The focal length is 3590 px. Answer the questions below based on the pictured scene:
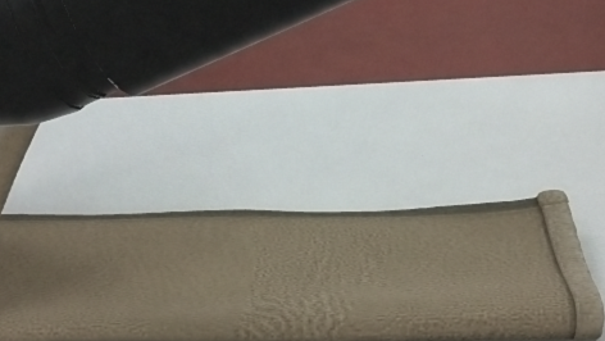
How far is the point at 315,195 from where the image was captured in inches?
88.83

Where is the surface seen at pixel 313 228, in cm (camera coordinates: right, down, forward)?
(0.7, 3.6, 219.5)

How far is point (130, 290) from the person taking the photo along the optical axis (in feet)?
6.948

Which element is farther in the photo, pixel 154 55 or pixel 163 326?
pixel 163 326

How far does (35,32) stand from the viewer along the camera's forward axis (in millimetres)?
1451

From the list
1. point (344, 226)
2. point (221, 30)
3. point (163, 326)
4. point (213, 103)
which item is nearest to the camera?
point (221, 30)

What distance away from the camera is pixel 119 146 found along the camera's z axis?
230.9 cm

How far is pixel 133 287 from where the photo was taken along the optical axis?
212.1 cm

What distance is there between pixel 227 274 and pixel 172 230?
0.209ft

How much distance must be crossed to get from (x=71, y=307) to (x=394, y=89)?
1.301 ft

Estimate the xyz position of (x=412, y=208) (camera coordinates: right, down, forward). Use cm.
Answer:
(6.9, 2.4, 224.5)

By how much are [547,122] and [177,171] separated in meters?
0.257

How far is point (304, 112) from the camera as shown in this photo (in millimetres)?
2365

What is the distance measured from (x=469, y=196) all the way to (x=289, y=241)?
143mm

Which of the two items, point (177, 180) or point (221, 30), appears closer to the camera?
point (221, 30)

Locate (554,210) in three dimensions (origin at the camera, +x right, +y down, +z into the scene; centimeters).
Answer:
(15.4, 2.5, 220.3)

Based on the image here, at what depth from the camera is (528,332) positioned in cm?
208.2

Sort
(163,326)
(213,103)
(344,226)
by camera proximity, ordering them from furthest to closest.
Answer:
(213,103) → (344,226) → (163,326)

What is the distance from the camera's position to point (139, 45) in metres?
1.445

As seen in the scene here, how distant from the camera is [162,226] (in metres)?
2.190

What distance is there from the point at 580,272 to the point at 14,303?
1.103ft

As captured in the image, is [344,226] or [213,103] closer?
[344,226]

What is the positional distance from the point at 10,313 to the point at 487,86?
47.2 cm
